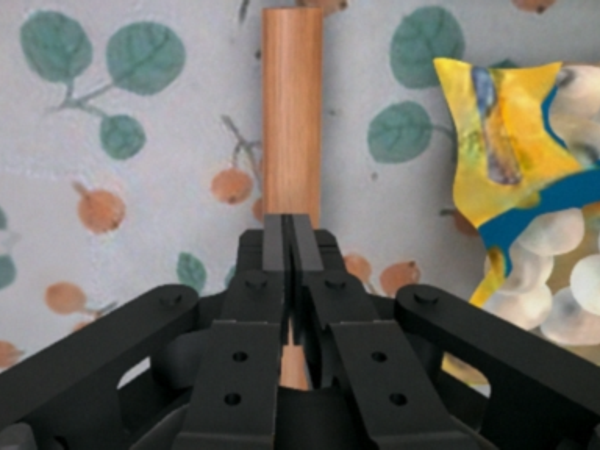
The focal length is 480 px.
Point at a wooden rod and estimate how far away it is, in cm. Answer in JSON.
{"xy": [296, 171], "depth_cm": 21.3}
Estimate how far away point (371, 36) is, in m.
0.21
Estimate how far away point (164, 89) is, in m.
0.22
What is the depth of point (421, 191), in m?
0.24
